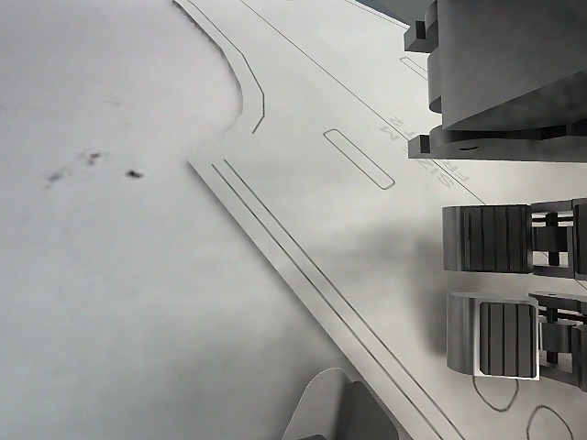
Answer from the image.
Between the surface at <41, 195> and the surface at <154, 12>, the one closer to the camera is the surface at <41, 195>.
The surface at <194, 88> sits 17 cm from the camera.
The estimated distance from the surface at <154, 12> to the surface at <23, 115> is 11 cm.
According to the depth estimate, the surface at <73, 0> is 19 cm from the camera.
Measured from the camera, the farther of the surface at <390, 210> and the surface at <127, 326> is the surface at <390, 210>.
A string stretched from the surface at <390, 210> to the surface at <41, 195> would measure 13 cm.
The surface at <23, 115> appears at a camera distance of 14 cm.
